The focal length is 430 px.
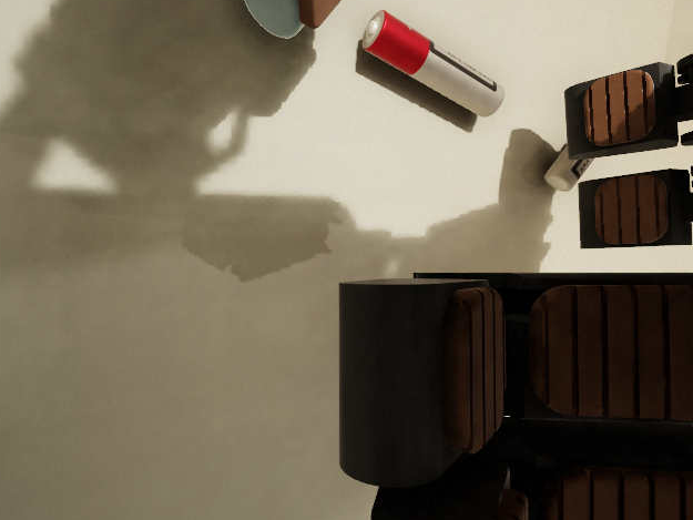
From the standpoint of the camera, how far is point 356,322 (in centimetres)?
4.3

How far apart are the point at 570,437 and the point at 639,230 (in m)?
0.073

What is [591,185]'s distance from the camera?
0.400 feet

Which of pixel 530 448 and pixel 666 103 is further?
pixel 666 103

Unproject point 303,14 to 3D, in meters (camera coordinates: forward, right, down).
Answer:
(0.081, -0.008, -0.046)

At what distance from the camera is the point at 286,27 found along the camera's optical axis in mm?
85

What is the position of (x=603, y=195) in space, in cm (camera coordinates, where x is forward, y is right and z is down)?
(11.8, 7.0, -1.7)

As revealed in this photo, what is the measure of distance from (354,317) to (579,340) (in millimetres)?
34

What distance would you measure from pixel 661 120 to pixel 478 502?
108 millimetres

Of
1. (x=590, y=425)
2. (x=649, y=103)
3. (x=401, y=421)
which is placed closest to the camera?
(x=401, y=421)

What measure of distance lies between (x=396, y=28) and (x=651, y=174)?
75 millimetres

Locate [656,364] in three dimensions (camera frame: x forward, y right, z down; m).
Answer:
(0.057, 0.041, 0.014)

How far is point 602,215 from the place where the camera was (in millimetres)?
119

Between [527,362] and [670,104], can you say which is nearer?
[527,362]

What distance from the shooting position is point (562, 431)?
6.7 centimetres

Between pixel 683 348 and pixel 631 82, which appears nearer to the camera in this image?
pixel 683 348

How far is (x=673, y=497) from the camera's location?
5.6 cm

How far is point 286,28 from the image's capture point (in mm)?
85

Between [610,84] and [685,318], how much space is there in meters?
0.081

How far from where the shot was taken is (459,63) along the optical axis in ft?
0.378

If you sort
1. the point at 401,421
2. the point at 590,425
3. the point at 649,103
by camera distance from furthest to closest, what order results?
the point at 649,103
the point at 590,425
the point at 401,421

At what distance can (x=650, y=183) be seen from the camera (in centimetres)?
11.0
